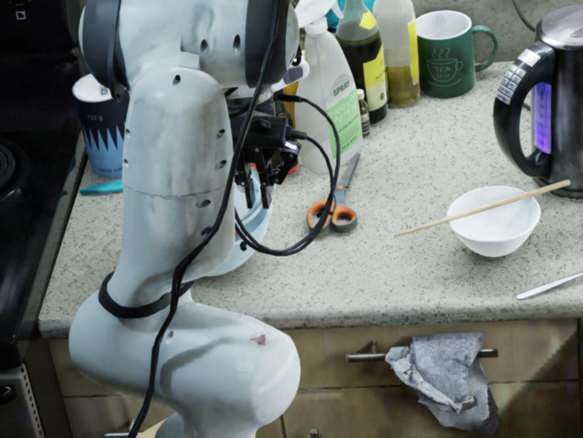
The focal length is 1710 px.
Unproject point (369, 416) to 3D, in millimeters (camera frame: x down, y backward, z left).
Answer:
(281, -2432, -111)

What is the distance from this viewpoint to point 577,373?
235.2cm

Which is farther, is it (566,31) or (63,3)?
(63,3)

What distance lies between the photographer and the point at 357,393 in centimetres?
240.8

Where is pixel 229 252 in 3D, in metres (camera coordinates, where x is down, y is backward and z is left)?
(0.033, -1.684, 0.061)

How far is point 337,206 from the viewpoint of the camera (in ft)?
8.030

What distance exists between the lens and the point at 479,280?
2294 millimetres

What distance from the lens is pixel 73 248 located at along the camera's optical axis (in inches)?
97.19

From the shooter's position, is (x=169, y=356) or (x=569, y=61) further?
(x=569, y=61)

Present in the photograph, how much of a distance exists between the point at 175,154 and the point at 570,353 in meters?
0.906

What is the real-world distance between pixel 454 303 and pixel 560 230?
0.207 m

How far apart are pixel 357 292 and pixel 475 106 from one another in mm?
474

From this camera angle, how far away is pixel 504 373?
2.363m

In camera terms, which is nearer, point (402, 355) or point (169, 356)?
point (169, 356)

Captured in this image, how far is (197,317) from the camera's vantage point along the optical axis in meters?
1.706

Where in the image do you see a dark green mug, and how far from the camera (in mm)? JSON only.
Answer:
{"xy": [456, 62], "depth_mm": 2633}

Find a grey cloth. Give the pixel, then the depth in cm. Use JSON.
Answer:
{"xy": [440, 373], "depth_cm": 229.3}

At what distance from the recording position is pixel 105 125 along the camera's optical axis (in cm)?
254.8

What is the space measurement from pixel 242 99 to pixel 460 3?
2.036ft
